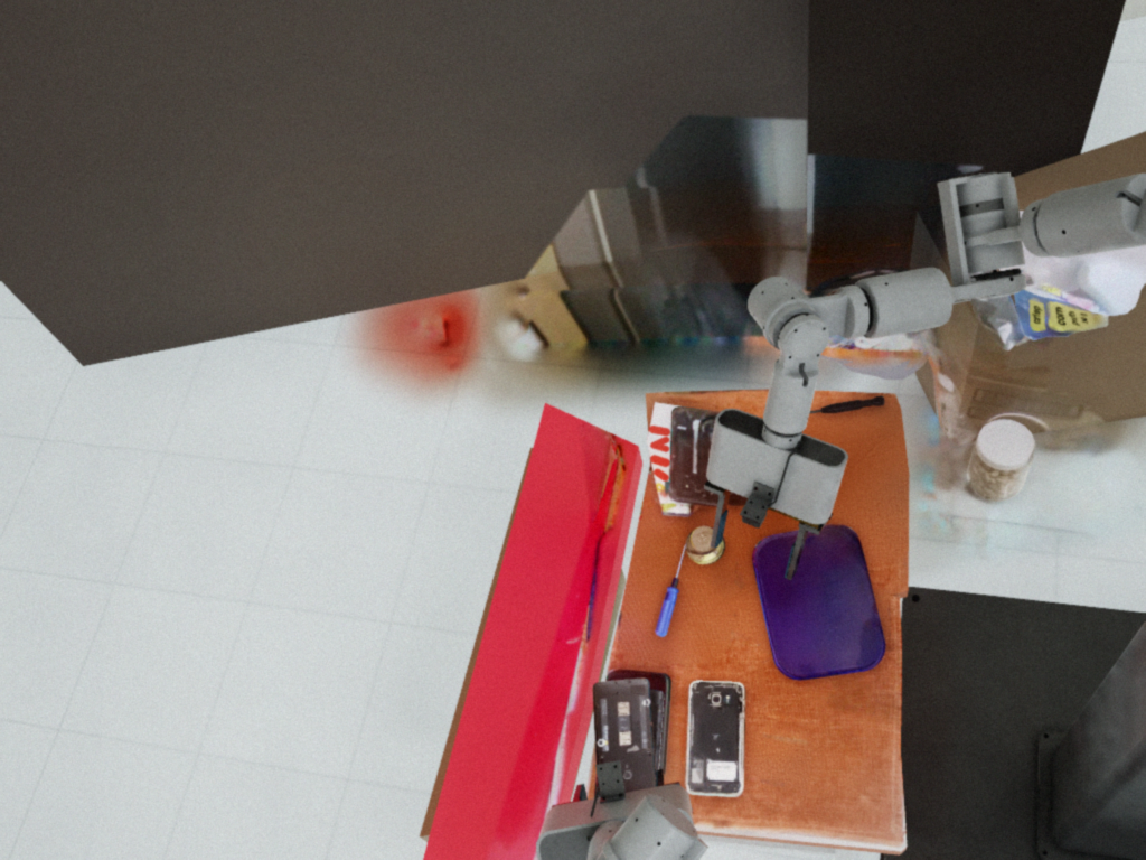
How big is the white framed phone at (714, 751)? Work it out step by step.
Actual size ≈ 14.2 cm
Opposite edges: (713, 796), (717, 681)
Apparent size = √((717 − 713)² + (796 − 681)²) = 115 px
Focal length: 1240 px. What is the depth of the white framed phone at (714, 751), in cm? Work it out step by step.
Distance from the camera = focal length × actual size ÷ apparent size = 1240 × 14.2 ÷ 115 = 153.1 cm
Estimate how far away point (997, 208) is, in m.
1.435
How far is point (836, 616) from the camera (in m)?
1.583
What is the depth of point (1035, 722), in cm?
175.1
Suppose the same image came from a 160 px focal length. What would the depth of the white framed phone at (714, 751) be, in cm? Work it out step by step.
Distance from the camera = focal length × actual size ÷ apparent size = 160 × 14.2 ÷ 115 = 19.8 cm
